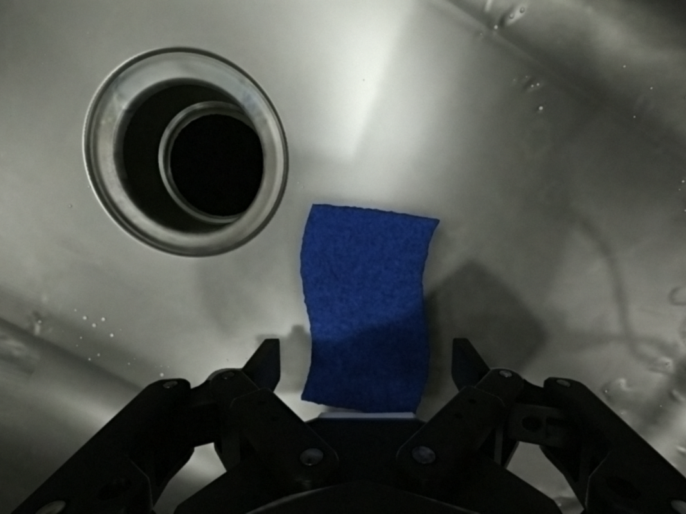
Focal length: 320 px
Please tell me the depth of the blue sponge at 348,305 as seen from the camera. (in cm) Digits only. 17.5
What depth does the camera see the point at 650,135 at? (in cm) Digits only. 16.3
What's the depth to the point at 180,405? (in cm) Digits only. 10.9
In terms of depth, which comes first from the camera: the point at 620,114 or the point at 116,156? point at 620,114
